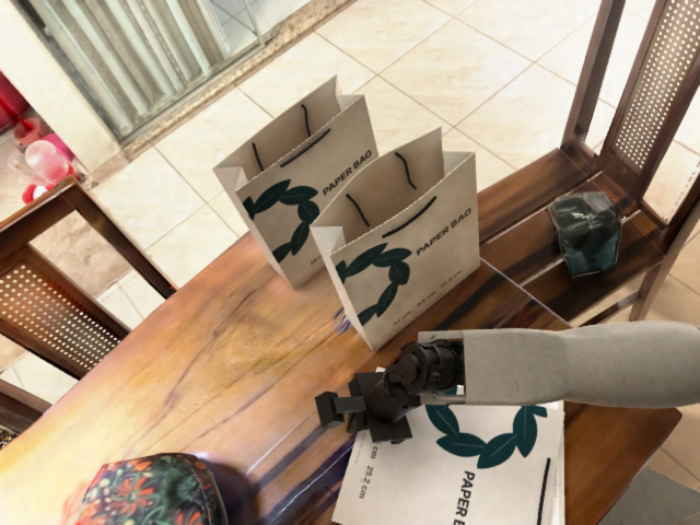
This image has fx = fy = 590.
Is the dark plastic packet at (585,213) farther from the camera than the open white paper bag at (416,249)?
Yes.
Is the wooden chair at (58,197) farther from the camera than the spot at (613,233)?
No.
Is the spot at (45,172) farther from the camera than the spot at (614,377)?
Yes.
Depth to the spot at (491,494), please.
The camera is 83.0 cm from the spot at (491,494).
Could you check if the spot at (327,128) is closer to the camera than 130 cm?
Yes.
